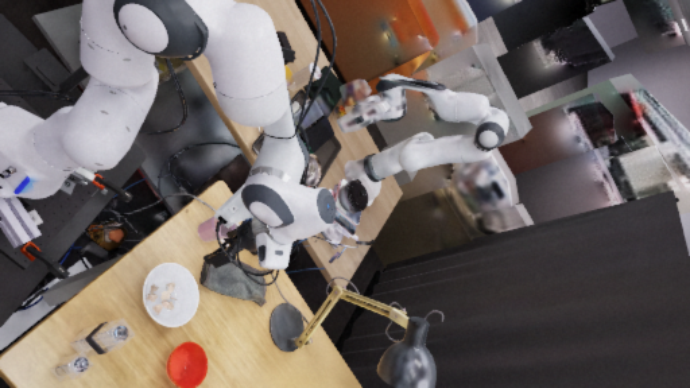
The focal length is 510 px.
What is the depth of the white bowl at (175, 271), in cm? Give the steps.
Real size ≈ 15.6 cm
Edges: (171, 263), (171, 327)
Apparent size = 327 - 263 = 64 px
Distance from the camera = focal length · real size / apparent size = 510 · 15.6 / 64 = 124.3 cm
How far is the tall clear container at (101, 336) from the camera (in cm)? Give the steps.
Real size ≈ 6.0 cm
Edges: (98, 324), (106, 352)
Apparent size = √((106 - 98)² + (352 - 324)²) = 29 px
Distance from the camera = focal length · real size / apparent size = 510 · 6.0 / 29 = 105.5 cm
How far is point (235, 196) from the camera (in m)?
1.050
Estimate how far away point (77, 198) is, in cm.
124.6
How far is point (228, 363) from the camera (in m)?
1.389
